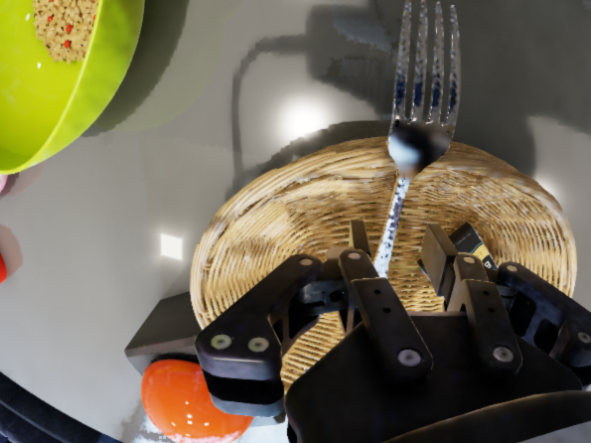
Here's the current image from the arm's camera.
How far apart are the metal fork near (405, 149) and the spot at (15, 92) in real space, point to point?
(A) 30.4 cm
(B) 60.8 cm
A
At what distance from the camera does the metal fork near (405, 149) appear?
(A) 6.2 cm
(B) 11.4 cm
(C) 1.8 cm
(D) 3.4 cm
B
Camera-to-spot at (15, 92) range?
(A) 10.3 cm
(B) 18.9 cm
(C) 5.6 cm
B
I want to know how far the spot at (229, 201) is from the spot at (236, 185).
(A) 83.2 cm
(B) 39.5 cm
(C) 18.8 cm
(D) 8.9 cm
D
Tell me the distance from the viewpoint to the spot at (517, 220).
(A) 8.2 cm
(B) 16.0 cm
B
